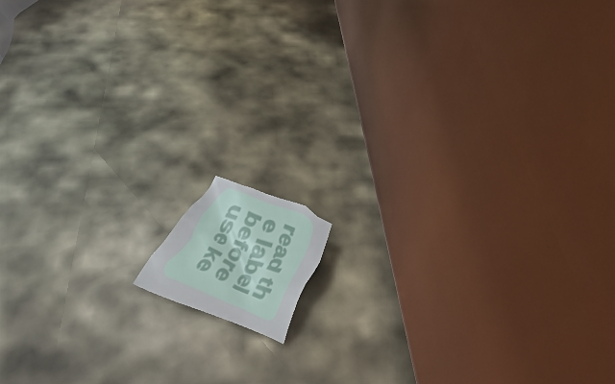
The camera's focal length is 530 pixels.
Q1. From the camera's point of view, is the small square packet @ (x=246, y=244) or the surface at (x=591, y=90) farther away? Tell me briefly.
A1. The small square packet @ (x=246, y=244) is more distant.

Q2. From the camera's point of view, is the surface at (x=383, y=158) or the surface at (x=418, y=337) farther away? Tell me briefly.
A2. The surface at (x=383, y=158) is more distant.

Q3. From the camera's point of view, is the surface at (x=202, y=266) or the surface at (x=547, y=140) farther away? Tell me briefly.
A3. The surface at (x=202, y=266) is more distant.

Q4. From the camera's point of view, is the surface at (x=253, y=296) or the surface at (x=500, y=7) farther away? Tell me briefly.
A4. The surface at (x=253, y=296) is more distant.

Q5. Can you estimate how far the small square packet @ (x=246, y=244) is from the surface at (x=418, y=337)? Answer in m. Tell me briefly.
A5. approx 0.054 m

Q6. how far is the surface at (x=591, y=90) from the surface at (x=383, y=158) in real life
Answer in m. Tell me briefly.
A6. The distance is about 0.093 m.

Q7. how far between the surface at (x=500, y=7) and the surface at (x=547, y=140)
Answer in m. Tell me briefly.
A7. 0.026 m or so.

